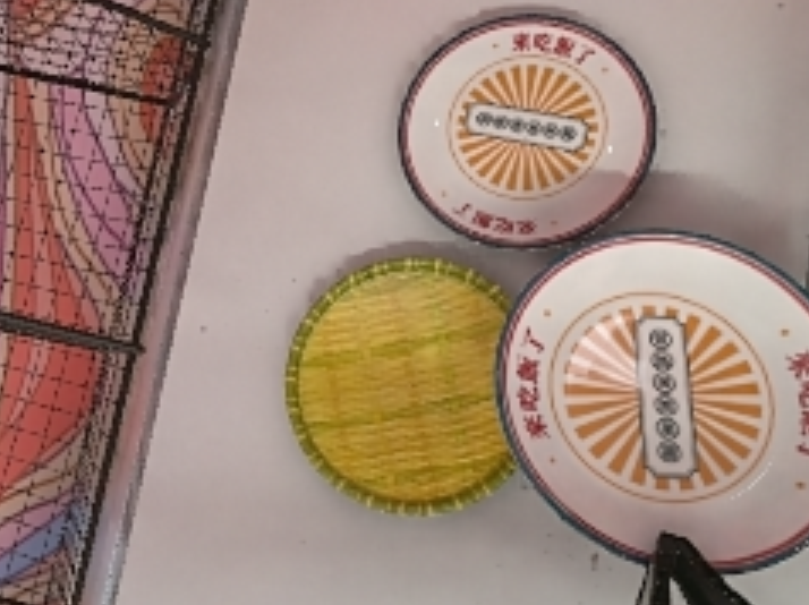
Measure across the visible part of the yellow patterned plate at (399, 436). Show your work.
Physical size ≈ 17.7 cm
Opposite edges: (395, 258), (405, 516)
Apparent size = √((405 − 395)² + (516 − 258)²) = 258 px
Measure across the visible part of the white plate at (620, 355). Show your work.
Physical size ≈ 19.6 cm
Opposite edges: (564, 520), (798, 285)
Apparent size = √((798 − 564)² + (520 − 285)²) = 332 px
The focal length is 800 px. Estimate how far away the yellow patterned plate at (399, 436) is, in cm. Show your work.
Distance = focal length × physical size ÷ apparent size = 800 × 17.7 ÷ 258 = 54.9 cm
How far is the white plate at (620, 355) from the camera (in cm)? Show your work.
Distance = focal length × physical size ÷ apparent size = 800 × 19.6 ÷ 332 = 47.2 cm
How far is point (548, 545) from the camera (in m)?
0.538
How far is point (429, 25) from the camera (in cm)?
62.9
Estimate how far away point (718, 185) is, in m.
0.561
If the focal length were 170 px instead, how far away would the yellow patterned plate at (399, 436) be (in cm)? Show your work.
Distance = focal length × physical size ÷ apparent size = 170 × 17.7 ÷ 258 = 11.7 cm
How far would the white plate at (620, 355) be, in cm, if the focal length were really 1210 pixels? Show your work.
Distance = focal length × physical size ÷ apparent size = 1210 × 19.6 ÷ 332 = 71.4 cm
